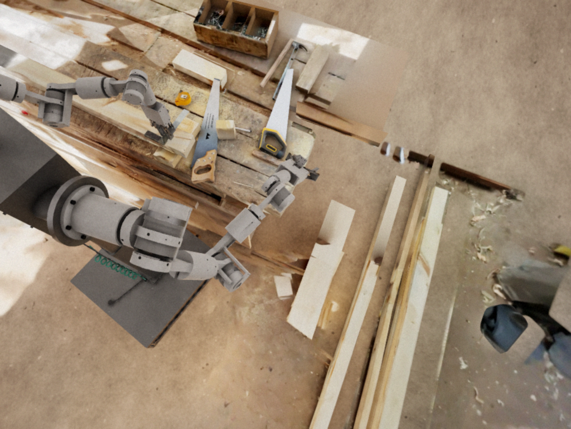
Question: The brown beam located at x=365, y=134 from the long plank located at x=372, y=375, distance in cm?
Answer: ~143 cm

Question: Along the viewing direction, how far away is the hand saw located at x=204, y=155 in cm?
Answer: ~170 cm

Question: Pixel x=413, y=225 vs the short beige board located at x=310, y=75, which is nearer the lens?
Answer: The short beige board located at x=310, y=75

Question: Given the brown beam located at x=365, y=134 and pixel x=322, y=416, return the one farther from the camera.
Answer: Pixel x=322, y=416

